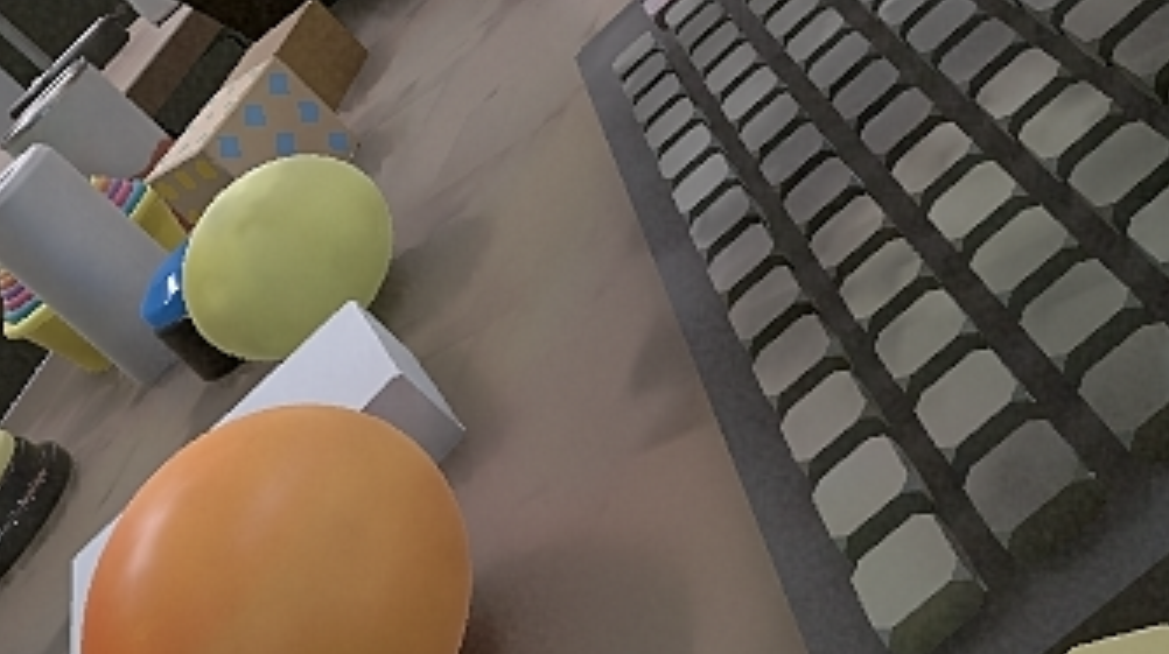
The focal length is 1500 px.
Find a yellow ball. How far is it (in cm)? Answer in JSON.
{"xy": [330, 232], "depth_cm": 44.0}
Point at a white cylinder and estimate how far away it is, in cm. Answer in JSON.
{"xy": [54, 197], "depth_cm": 56.4}
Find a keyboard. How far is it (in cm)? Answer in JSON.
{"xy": [1013, 424], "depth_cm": 19.5}
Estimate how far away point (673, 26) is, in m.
0.391
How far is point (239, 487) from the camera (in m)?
0.257
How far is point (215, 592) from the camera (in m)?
0.246
